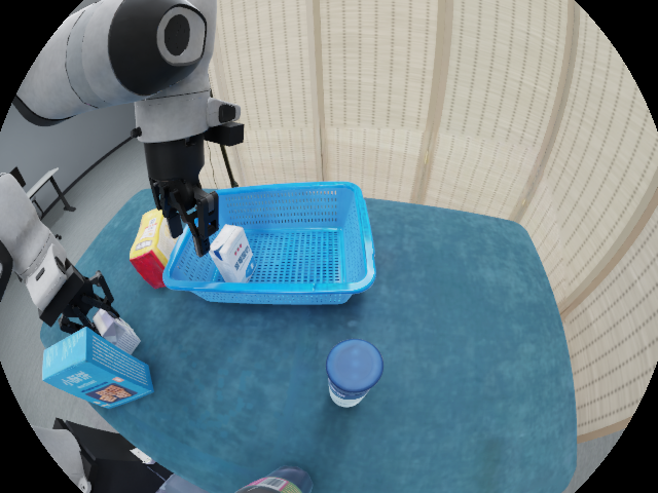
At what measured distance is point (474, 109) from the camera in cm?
67.4

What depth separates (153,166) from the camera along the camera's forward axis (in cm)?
20.3

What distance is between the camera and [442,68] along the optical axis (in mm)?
620

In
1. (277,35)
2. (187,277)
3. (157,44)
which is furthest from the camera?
(277,35)

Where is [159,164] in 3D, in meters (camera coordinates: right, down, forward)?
(-0.180, -0.087, 0.201)

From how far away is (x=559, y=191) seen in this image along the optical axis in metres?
0.57

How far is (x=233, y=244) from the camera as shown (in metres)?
0.38

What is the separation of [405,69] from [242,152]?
2.987 ft

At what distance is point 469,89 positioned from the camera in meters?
0.63

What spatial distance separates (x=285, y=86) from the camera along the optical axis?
0.87 m

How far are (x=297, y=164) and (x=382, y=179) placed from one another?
1.418 ft

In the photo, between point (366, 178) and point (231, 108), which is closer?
point (231, 108)

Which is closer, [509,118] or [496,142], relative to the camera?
[509,118]

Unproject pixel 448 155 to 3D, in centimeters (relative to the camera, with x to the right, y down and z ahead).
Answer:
(49.3, -37.4, 85.5)

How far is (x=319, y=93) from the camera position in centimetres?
86.2

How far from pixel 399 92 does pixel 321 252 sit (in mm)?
709

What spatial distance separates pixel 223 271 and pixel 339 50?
876 mm
